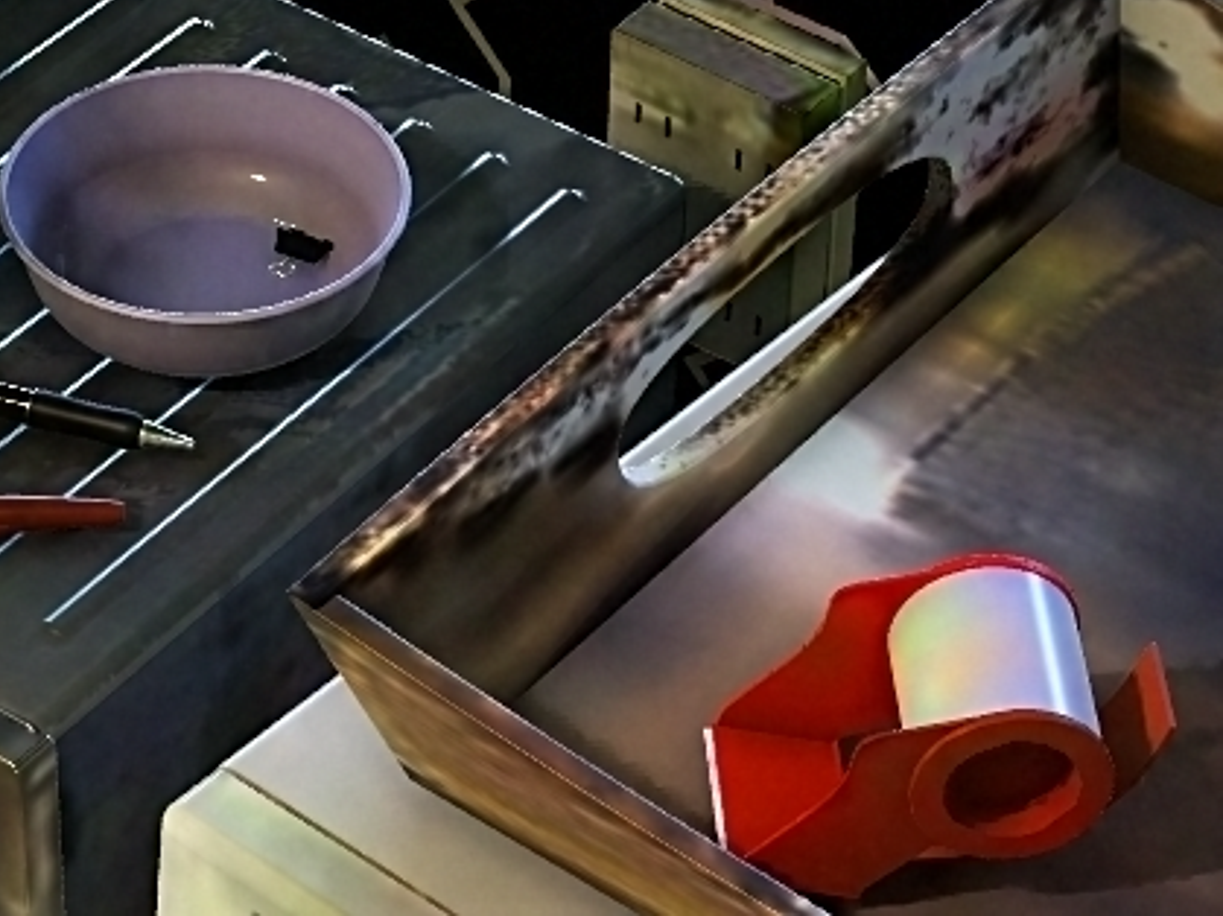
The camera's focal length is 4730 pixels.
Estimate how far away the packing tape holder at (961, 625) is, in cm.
112.9
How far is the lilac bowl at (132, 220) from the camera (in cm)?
134.6
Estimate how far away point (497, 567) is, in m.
1.156
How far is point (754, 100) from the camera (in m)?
1.526
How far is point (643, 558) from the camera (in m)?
1.200
